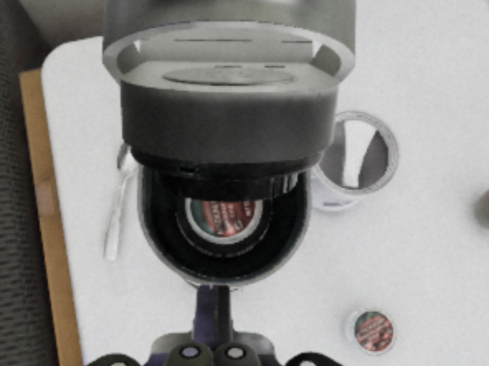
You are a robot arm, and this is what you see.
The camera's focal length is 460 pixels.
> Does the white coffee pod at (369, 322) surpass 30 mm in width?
Yep.
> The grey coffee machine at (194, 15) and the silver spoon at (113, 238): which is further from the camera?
the silver spoon
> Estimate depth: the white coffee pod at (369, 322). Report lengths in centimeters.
I'd estimate 49.4 cm.
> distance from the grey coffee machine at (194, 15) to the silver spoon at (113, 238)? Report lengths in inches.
Straight line: 16.6 in.
